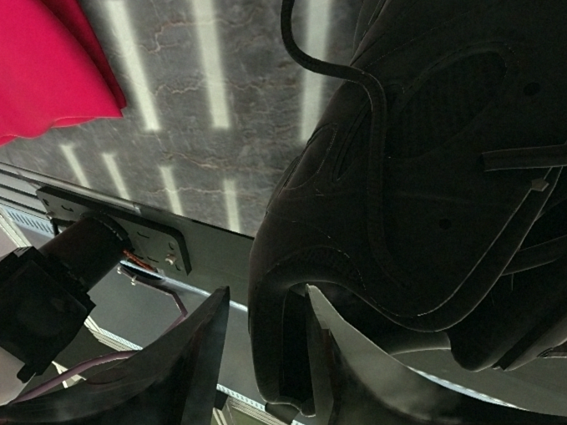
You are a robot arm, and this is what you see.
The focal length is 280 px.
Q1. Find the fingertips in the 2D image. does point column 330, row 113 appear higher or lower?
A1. higher

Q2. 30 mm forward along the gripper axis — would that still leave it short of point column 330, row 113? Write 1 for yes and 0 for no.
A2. 0

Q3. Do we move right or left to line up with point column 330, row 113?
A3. right

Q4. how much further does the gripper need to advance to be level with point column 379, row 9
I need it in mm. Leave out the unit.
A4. 38

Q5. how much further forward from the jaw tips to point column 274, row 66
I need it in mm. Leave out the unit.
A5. 87

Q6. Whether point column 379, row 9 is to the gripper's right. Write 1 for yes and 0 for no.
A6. 1

